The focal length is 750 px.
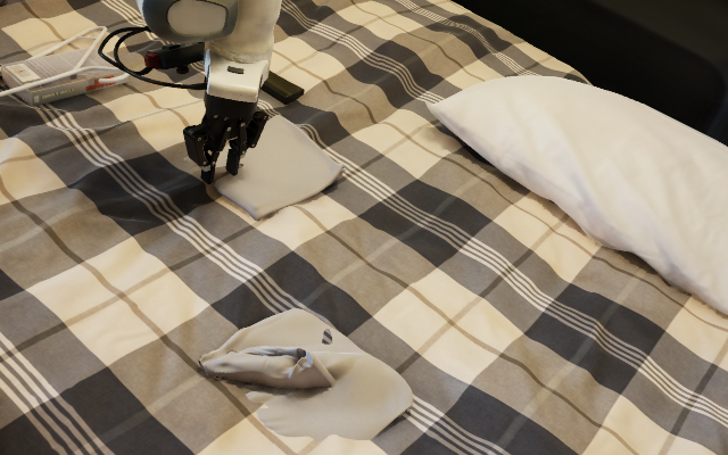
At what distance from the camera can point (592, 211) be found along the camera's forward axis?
1.213 meters

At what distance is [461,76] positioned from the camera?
5.085 feet

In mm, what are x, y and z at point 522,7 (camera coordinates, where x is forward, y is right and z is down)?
(2361, 502, -696)

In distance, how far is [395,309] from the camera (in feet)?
3.306

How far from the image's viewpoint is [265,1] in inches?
36.02

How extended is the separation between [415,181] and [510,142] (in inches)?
6.91

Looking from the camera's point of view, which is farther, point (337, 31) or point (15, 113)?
point (337, 31)

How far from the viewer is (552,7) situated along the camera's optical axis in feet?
7.575

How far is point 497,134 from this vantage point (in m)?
1.288

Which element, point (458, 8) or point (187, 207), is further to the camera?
point (458, 8)

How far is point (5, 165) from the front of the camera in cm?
104.4

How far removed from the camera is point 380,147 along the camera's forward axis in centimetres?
131.6

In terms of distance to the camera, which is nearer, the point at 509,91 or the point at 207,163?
the point at 207,163

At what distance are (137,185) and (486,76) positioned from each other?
803mm

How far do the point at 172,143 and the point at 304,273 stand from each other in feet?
1.108

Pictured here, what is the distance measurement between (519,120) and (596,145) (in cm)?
13.7

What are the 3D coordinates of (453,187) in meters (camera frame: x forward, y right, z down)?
(1.251, 0.150, -0.068)
